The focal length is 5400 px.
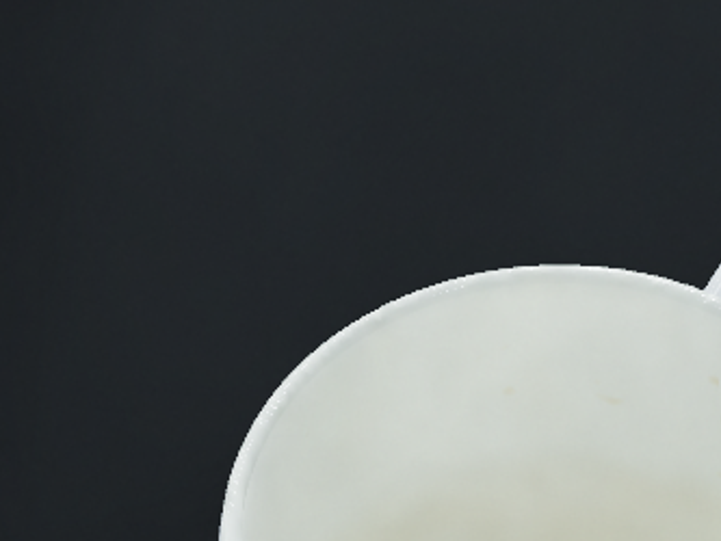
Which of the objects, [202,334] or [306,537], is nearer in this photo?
[306,537]

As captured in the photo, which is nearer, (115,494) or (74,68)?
(115,494)

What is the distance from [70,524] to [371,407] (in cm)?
9.2

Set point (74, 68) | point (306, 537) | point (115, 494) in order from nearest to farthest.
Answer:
point (306, 537) < point (115, 494) < point (74, 68)

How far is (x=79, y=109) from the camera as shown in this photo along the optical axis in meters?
0.828

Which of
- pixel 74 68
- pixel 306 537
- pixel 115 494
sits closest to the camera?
pixel 306 537

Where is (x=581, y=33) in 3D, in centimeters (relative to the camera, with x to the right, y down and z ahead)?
(3.4, -3.7, 83.3)

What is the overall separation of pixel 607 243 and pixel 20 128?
0.093m

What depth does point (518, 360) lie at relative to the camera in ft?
2.301

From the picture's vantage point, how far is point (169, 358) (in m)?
0.796

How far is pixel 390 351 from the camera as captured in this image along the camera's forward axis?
0.689m

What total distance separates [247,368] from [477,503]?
0.077m

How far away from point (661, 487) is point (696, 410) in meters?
0.021

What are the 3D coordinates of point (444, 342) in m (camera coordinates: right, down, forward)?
(0.011, 0.009, 0.694)

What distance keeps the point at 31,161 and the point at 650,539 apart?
13.8 centimetres

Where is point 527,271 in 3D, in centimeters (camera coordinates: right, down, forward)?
(2.1, 0.0, 68.6)

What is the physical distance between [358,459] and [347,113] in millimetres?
130

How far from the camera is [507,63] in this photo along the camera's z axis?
0.830 m

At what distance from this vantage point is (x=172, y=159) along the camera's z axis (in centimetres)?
82.0

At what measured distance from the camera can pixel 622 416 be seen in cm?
71.0

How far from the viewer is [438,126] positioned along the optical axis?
2.698 ft

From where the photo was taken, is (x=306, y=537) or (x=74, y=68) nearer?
(x=306, y=537)

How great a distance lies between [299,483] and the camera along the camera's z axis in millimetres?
695
